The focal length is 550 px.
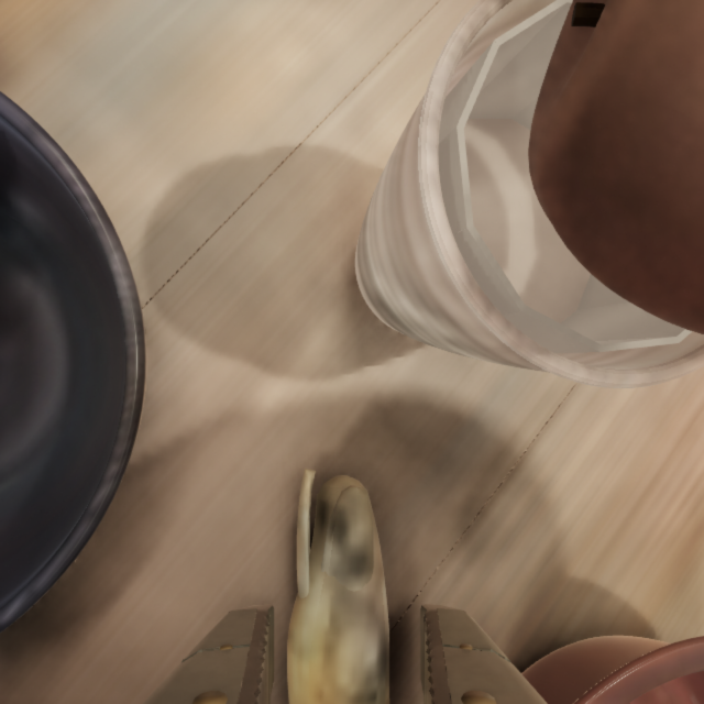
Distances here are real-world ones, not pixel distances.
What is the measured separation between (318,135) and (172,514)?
14.9 centimetres

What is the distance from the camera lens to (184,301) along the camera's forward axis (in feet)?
0.641

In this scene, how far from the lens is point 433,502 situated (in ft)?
0.709

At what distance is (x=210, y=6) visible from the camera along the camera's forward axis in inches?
7.86

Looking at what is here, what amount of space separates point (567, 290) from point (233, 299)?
113 millimetres

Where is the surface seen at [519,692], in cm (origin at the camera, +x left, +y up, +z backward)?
(-3.5, -7.0, -11.3)

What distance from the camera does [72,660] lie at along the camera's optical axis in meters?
0.185

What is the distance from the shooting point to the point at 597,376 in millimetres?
105

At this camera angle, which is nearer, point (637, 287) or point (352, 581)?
point (637, 287)

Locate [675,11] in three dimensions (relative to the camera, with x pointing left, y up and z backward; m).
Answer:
(-0.030, 0.032, -0.051)

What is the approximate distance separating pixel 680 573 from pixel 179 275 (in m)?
0.247

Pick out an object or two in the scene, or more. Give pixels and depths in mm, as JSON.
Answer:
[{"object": "yellow banana", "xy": [355, 607], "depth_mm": 180}]

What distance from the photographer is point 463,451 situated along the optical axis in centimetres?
22.0

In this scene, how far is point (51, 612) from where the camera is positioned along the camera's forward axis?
0.183m

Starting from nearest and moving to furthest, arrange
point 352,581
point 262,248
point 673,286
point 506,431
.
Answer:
point 673,286
point 352,581
point 262,248
point 506,431

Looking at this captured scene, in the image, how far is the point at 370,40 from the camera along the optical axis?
0.701ft

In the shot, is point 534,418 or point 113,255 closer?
point 113,255
